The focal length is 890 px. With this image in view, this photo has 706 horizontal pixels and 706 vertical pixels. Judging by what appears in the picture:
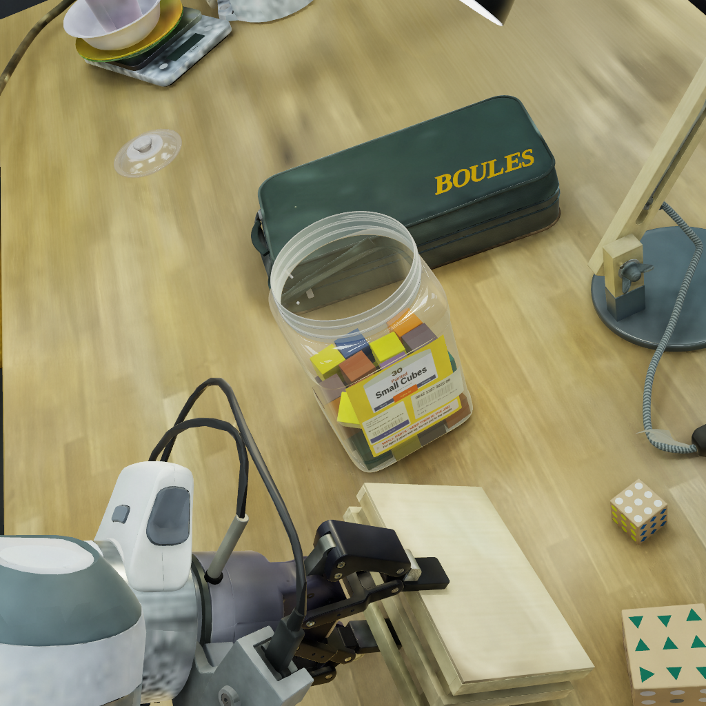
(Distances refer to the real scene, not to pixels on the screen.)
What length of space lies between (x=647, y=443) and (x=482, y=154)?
1.085 ft

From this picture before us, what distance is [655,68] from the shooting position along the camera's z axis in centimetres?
102.5

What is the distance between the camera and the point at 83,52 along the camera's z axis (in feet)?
4.30

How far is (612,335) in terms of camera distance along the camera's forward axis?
2.655 ft

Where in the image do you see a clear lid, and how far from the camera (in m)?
(150, 158), 1.149 m

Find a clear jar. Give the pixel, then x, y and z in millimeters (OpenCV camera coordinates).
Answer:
(335,281), at (-15, -61, 768)

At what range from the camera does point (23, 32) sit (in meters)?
1.51

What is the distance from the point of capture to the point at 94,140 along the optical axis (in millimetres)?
1239

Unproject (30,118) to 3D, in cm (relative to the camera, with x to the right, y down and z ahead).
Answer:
(-47.7, -34.7, 132.2)

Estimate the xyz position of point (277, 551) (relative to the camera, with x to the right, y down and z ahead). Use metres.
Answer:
(-0.064, 0.169, 0.760)

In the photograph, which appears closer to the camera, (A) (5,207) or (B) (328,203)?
(B) (328,203)

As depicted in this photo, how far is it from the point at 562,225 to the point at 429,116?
259 millimetres

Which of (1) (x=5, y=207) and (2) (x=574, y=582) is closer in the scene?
(2) (x=574, y=582)

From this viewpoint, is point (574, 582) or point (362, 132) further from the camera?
point (362, 132)

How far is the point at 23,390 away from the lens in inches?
37.96

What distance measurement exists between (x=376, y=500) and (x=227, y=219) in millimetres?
533

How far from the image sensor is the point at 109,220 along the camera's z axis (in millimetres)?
1116

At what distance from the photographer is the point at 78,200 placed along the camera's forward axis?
1160 mm

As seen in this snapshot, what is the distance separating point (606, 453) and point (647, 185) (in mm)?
221
